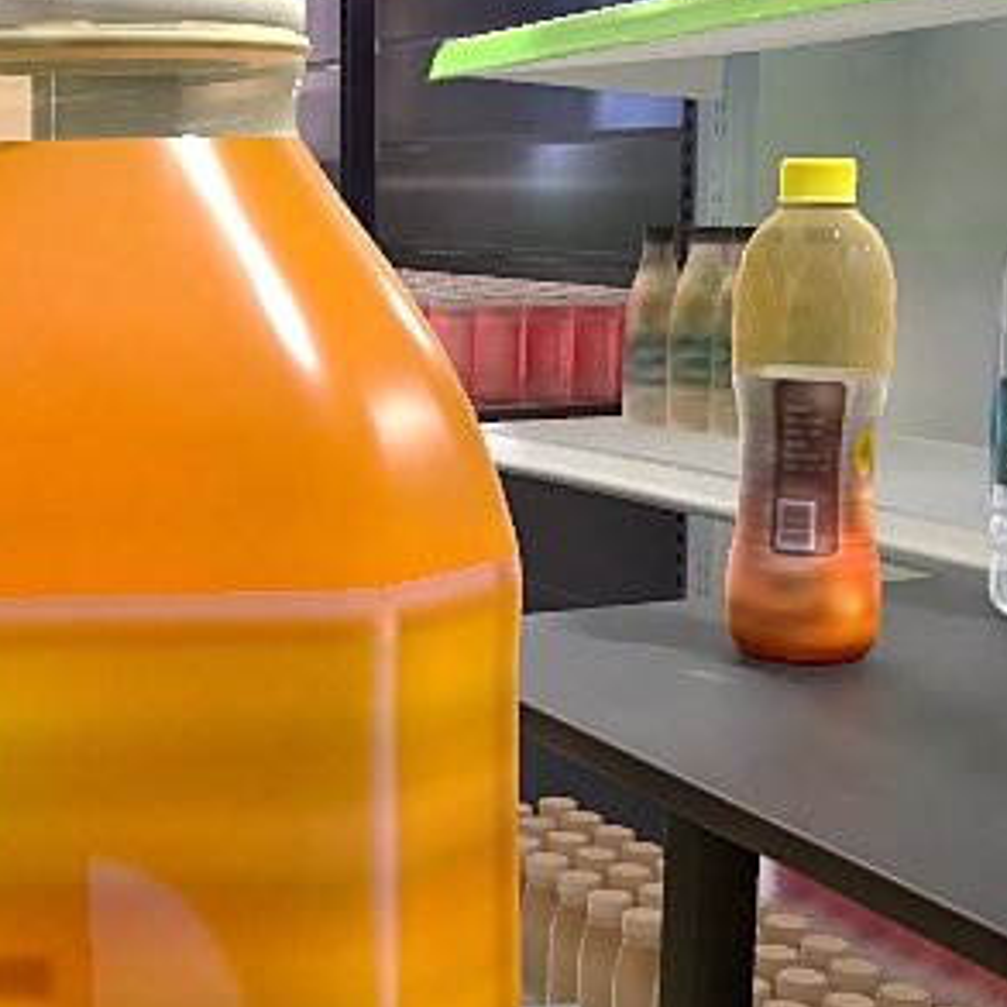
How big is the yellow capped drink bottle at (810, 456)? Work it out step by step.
True size ≈ 19.8 cm
Opposite edges: (805, 666), (817, 203)
Size in the image = sqrt((817 - 805)^2 + (666 - 203)^2) = 463 px
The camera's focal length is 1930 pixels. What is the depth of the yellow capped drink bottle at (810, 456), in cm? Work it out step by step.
Distance from the camera = focal length * true size / size in the image = 1930 * 19.8 / 463 = 82.5 cm
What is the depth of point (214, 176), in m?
0.138
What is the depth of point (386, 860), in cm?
13.1
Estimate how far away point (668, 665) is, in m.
0.847
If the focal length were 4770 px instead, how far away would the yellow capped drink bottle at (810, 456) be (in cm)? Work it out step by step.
Distance from the camera = focal length * true size / size in the image = 4770 * 19.8 / 463 = 204.0 cm
